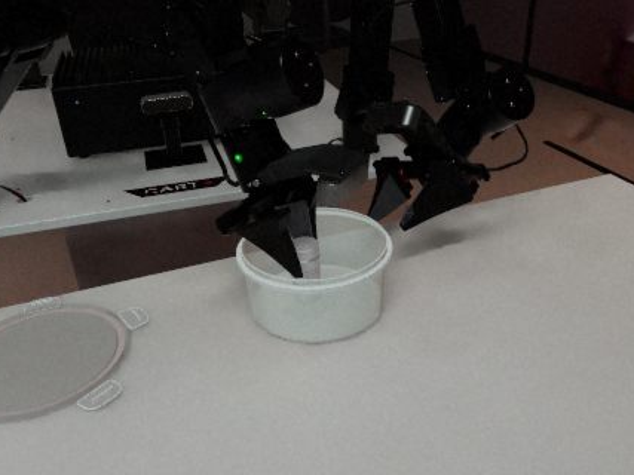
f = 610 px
I'd like the distance from the camera to the point at (230, 76).
I'd estimate 54.2 cm.
I'd like the distance from the camera to the point at (364, 91).
I'd estimate 94.2 cm.
I'd like the distance from the camera to the point at (325, 91).
I'd estimate 138.7 cm.
I'd like the distance from the camera to the point at (97, 456).
I'd estimate 48.6 cm.
I'd like the distance from the camera to the point at (74, 165).
I'd estimate 104.1 cm.
